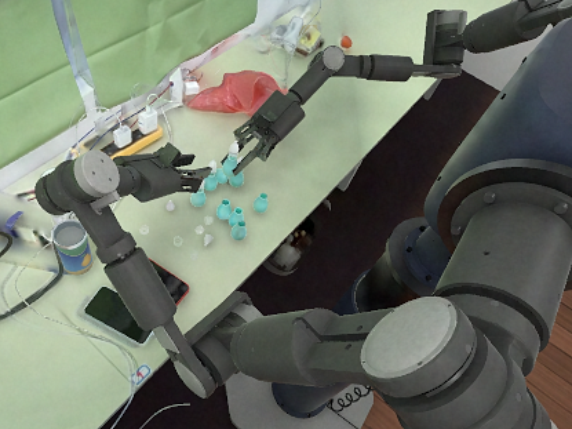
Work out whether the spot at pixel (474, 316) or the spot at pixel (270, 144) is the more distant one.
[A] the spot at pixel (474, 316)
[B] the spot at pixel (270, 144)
B
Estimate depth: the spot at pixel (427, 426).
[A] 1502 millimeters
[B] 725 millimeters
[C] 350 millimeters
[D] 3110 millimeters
C
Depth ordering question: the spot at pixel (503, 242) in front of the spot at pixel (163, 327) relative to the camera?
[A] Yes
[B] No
A
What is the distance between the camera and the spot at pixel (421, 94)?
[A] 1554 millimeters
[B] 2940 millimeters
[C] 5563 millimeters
A
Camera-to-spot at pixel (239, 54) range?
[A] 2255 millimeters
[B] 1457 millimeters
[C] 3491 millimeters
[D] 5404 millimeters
B
